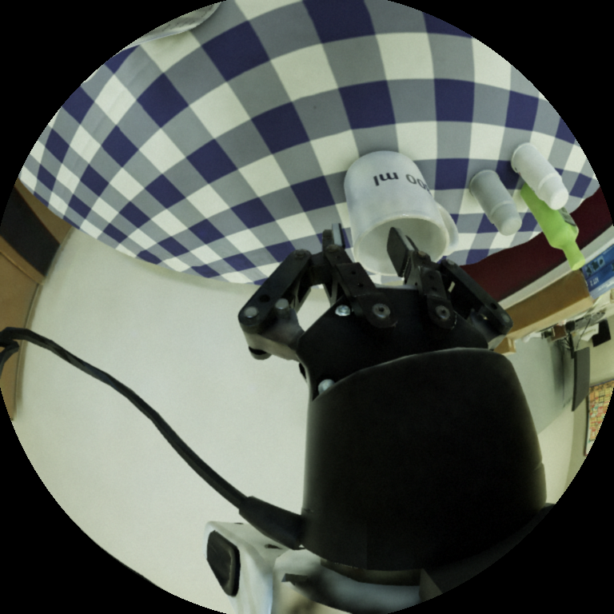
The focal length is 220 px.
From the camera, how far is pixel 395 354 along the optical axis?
0.070 m

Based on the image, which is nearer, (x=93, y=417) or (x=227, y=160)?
(x=227, y=160)

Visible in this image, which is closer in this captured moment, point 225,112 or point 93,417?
point 225,112

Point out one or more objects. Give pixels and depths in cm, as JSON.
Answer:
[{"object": "green bottle", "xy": [527, 195], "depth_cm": 14.1}, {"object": "grey shaker", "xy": [484, 184], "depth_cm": 14.9}]

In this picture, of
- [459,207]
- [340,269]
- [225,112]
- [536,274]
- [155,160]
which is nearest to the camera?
[340,269]

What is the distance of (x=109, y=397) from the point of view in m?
0.378

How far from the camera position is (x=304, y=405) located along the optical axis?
48.7 centimetres

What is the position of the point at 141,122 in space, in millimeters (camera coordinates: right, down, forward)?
(-161, -179, 113)

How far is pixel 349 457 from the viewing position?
0.035m

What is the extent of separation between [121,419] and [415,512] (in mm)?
660

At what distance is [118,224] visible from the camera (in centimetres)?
23.9

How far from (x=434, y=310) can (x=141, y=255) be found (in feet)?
1.471

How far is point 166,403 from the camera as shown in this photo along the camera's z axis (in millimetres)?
420

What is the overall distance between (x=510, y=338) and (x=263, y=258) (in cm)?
85.1

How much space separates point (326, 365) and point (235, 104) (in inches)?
8.22

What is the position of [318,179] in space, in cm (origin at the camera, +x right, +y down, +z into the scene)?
(1.2, -13.4, 20.4)

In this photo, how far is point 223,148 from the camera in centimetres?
16.3

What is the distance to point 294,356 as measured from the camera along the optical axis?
0.271 ft
